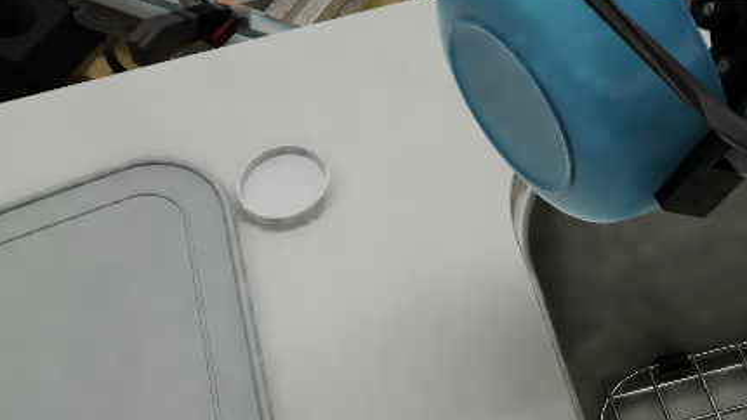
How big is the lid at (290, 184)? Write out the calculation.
Actual span ~ 4.4 cm
Opposite edges: (236, 184), (330, 184)
Span in pixels = 330 - 236 = 94 px
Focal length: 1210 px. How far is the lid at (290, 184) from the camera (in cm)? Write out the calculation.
Depth = focal length * actual span / span in pixels = 1210 * 4.4 / 94 = 56.6 cm
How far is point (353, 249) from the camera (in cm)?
52.9
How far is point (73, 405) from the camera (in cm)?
49.8
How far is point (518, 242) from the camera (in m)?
0.519
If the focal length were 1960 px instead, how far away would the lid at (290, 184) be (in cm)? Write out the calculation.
Depth = focal length * actual span / span in pixels = 1960 * 4.4 / 94 = 91.7 cm
